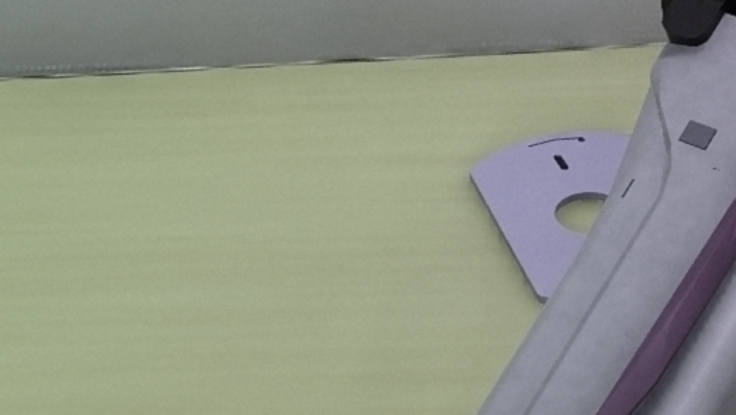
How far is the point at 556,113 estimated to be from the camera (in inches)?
40.26

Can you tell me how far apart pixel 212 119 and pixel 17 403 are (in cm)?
16.5

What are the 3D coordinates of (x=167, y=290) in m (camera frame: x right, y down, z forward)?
(-0.067, 0.027, 0.950)

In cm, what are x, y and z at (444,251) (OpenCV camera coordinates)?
(2.6, 1.5, 96.0)

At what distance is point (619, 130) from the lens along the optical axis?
1012 mm

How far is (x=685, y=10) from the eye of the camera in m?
0.621

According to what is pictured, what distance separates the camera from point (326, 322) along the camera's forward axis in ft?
3.058

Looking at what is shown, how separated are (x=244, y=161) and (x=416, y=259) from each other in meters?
0.085

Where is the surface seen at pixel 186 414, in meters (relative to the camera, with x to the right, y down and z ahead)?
(-0.057, 0.065, 0.898)

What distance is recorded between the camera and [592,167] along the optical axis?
98.8 centimetres

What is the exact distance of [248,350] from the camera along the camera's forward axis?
922 mm

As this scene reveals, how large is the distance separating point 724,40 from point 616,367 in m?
0.080

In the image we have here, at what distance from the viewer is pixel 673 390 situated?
58.1 centimetres

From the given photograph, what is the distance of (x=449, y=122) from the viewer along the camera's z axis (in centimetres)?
102.2

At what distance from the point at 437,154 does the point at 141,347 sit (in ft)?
0.464

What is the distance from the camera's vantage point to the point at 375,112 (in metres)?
1.029

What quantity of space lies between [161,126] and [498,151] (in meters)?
0.123
